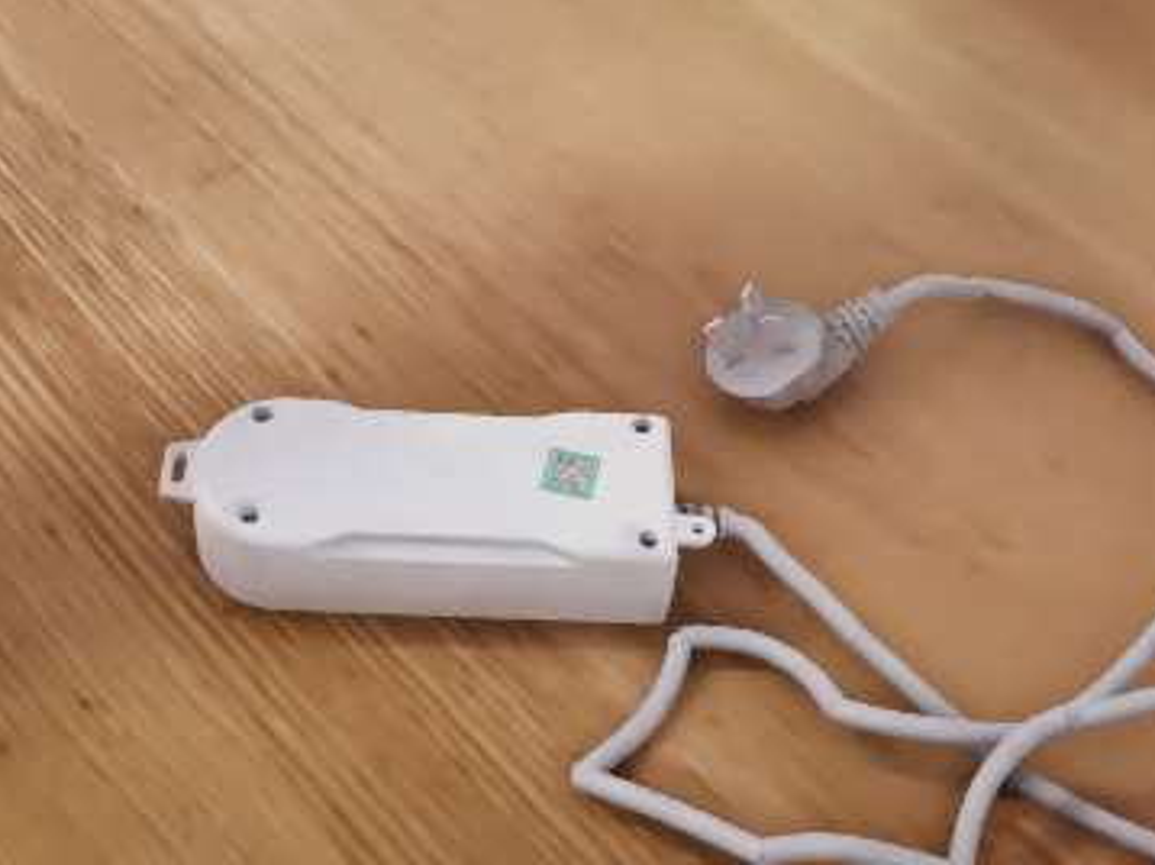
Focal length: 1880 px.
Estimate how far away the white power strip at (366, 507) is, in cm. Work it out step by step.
Real span ≈ 14.9 cm
Endpoints: (167, 498), (728, 525)
Apparent span = √((728 − 167)² + (525 − 498)²) = 562 px
Depth = focal length × real span / apparent span = 1880 × 14.9 / 562 = 49.8 cm
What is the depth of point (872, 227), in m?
0.642
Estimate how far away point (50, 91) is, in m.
0.644
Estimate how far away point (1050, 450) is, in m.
0.580
